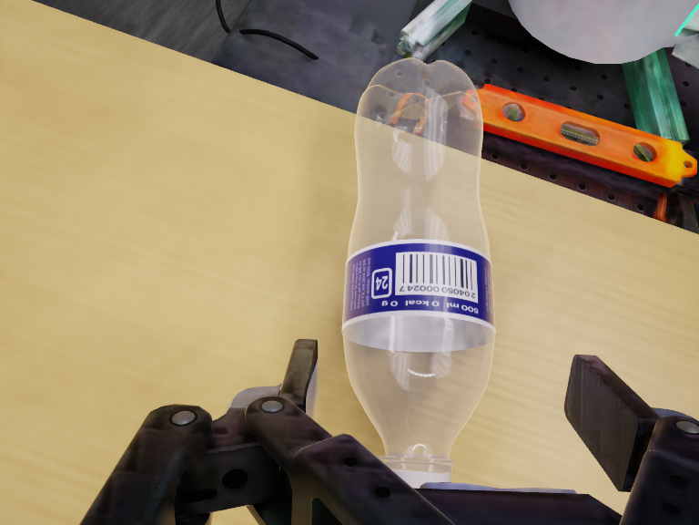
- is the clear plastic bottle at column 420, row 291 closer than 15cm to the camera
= no
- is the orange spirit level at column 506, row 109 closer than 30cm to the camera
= no
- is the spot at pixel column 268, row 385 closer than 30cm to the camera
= yes
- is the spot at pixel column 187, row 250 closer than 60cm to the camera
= yes
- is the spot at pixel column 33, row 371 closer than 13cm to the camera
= no
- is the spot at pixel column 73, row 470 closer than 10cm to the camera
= no
